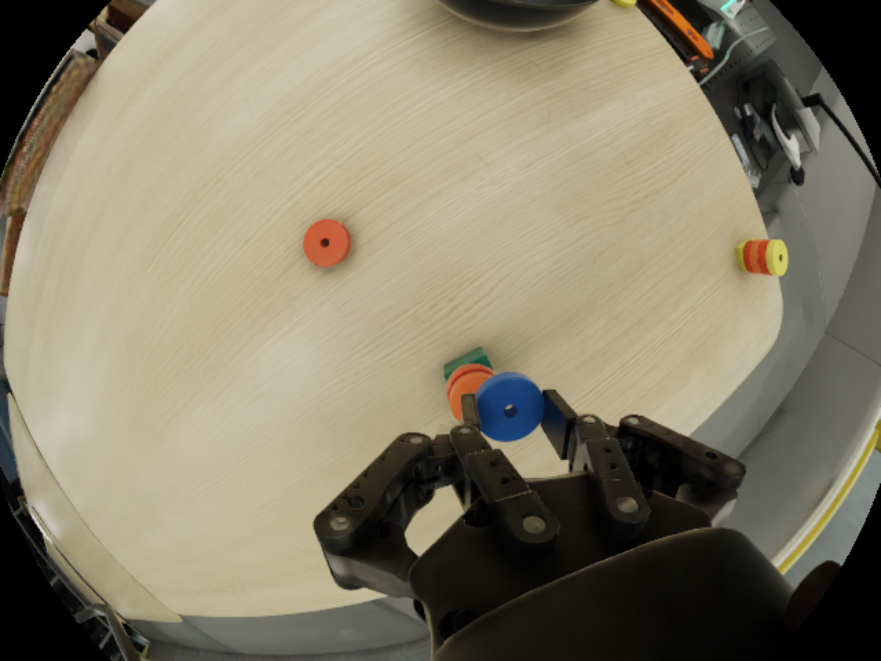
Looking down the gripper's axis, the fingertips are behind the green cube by 7.7cm.
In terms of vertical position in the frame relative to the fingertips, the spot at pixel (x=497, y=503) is further down.
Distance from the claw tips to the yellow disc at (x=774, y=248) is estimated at 30.4cm.
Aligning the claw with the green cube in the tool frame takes 2.1cm left and 0.2cm up.
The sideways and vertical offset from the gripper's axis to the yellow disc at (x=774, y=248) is 27.9cm right and 11.3cm up.
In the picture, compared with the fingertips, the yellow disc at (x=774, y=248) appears higher.
